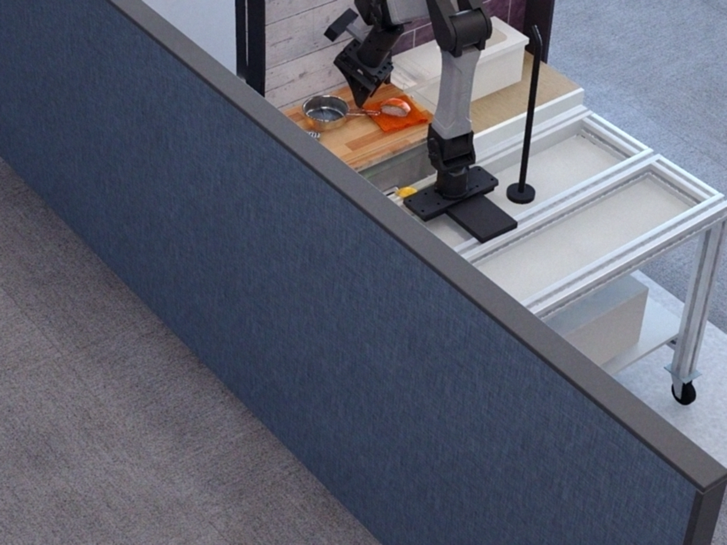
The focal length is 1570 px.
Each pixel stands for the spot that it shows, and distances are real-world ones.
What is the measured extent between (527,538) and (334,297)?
58.1cm

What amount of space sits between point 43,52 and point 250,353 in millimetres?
896

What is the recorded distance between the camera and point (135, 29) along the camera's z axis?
320.2cm

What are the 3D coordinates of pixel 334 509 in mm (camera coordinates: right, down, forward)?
(-60, 492, 3257)

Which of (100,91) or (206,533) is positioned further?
(100,91)

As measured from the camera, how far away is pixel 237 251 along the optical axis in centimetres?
321.2

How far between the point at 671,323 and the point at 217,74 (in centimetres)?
115.2

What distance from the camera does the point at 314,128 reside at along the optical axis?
332.5 centimetres

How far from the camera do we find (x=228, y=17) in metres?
3.901

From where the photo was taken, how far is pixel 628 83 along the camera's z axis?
4529 millimetres

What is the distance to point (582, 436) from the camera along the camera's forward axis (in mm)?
2461

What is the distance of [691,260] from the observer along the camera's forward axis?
154.28 inches

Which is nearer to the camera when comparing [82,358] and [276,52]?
[276,52]

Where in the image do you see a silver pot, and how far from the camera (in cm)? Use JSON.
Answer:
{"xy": [319, 117], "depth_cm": 335.7}

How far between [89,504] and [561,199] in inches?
45.41

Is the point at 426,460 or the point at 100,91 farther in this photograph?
the point at 100,91

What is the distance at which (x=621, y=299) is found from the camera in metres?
3.261

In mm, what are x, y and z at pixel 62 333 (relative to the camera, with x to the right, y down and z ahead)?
(-696, 142, 3641)
